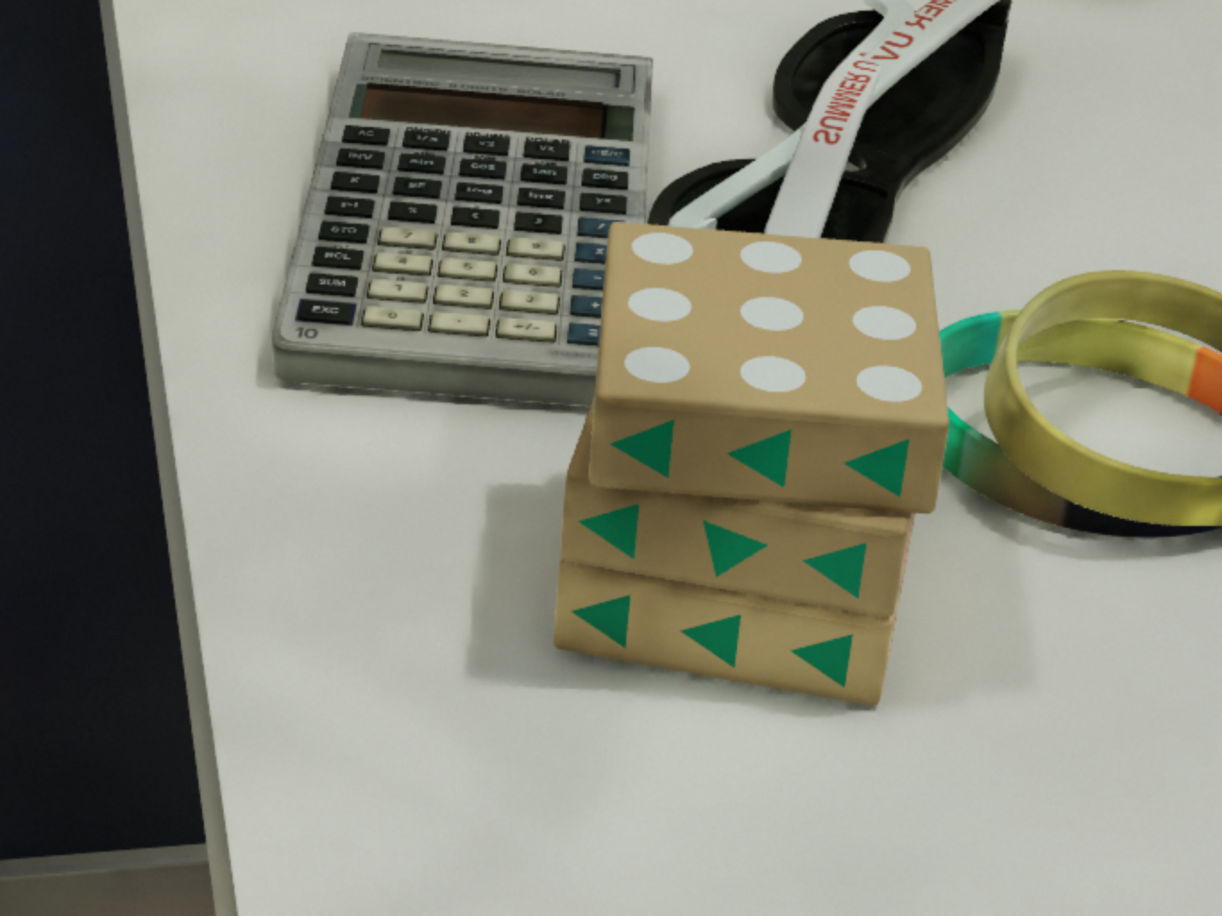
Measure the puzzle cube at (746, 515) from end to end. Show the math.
True span ≈ 7.7 cm
Opposite edges: (718, 677), (795, 236)
Apparent span = √((795 - 718)² + (677 - 236)²) = 448 px
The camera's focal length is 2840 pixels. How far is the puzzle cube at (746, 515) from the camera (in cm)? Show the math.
Depth = focal length · true span / apparent span = 2840 · 7.7 / 448 = 48.8 cm
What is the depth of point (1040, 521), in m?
0.524
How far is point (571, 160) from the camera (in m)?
0.609
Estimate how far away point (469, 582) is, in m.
0.498
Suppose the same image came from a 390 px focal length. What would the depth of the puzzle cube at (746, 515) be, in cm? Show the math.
Depth = focal length · true span / apparent span = 390 · 7.7 / 448 = 6.7 cm
